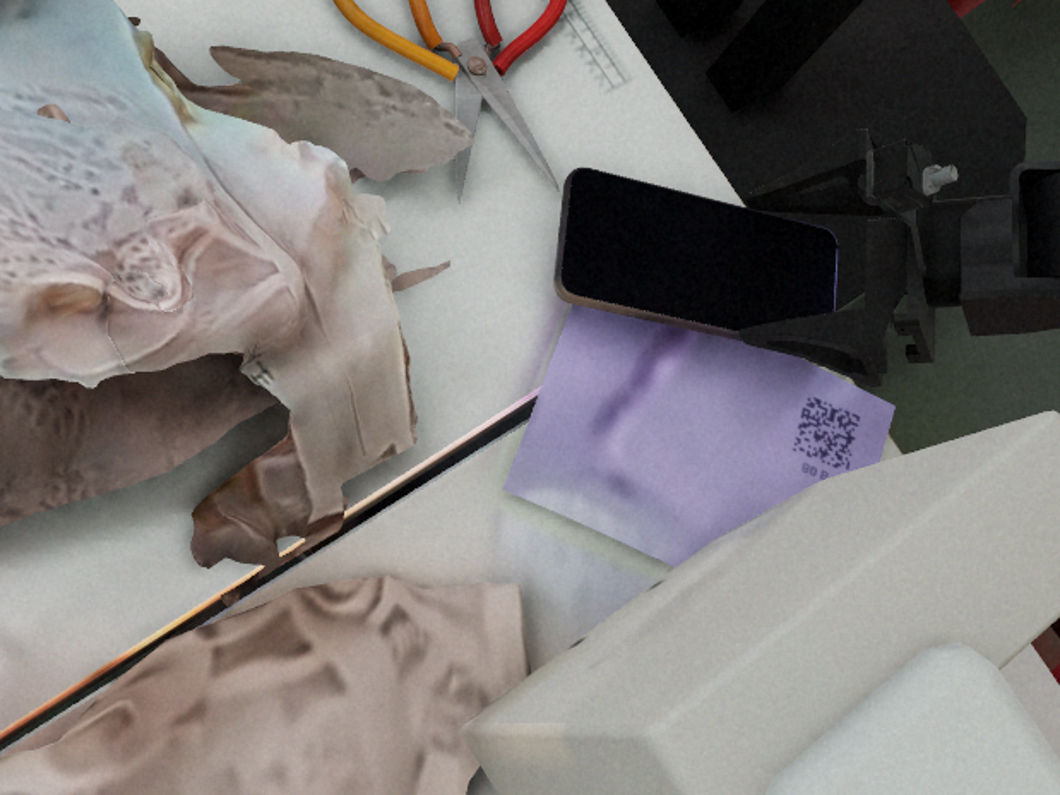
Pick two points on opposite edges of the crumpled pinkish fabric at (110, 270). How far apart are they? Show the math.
True size ≈ 16.4 cm
Opposite edges: (1, 376), (261, 125)
Size in pixels = √((261 − 1)² + (376 − 125)²) = 361 px
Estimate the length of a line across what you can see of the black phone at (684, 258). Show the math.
True size ≈ 16.5 cm
Opposite edges: (558, 231), (835, 292)
Size in pixels = √((835 − 558)² + (292 − 231)²) = 284 px
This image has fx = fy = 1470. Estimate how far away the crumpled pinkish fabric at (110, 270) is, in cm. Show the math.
Depth = focal length × true size / size in pixels = 1470 × 16.4 / 361 = 66.8 cm
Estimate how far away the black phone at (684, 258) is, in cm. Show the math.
Depth = focal length × true size / size in pixels = 1470 × 16.5 / 284 = 85.4 cm
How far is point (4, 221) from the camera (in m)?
0.626
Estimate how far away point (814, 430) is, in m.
0.852
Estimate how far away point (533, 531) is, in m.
0.775
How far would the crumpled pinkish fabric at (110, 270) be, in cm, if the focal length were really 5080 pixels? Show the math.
Depth = focal length × true size / size in pixels = 5080 × 16.4 / 361 = 230.8 cm
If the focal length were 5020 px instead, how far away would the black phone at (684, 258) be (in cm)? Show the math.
Depth = focal length × true size / size in pixels = 5020 × 16.5 / 284 = 291.7 cm
